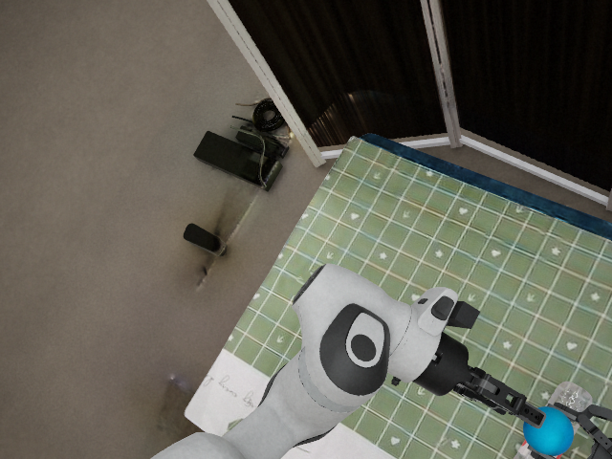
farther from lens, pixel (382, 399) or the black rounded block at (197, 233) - the black rounded block at (197, 233)
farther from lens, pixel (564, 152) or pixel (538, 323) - pixel (564, 152)
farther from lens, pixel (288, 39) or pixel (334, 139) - pixel (334, 139)
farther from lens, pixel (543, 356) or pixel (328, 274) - pixel (543, 356)
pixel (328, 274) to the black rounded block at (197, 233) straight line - 1.54 meters
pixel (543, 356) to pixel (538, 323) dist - 0.06 meters
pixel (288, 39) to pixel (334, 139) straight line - 0.53 meters
